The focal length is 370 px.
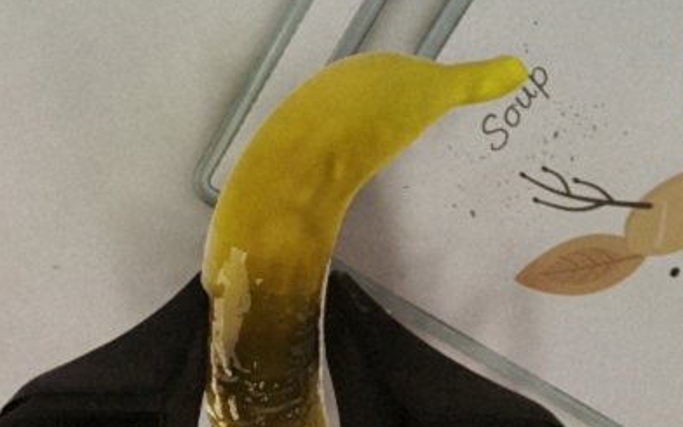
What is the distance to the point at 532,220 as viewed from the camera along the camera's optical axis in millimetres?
195

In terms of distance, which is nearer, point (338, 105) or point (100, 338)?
point (338, 105)

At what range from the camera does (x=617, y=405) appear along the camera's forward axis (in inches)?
9.19

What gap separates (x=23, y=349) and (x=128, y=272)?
0.07m

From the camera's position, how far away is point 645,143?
195 mm

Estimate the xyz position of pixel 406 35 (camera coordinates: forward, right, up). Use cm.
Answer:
(17.1, 2.8, 8.5)

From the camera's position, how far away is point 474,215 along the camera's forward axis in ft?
0.62

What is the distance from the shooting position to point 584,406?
0.755ft

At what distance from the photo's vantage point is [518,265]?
0.20 metres

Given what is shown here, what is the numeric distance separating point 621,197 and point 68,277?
0.895 ft

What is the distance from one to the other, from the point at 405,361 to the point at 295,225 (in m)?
0.04

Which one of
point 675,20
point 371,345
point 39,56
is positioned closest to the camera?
point 371,345

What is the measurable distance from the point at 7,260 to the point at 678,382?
348mm

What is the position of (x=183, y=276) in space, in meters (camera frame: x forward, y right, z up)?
(0.182, -0.083, -0.031)

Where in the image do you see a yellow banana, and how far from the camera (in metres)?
(260, 408), 0.098 metres

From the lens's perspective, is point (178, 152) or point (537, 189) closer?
point (178, 152)

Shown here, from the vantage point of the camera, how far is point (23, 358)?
0.580ft

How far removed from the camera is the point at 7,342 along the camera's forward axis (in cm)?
17.3
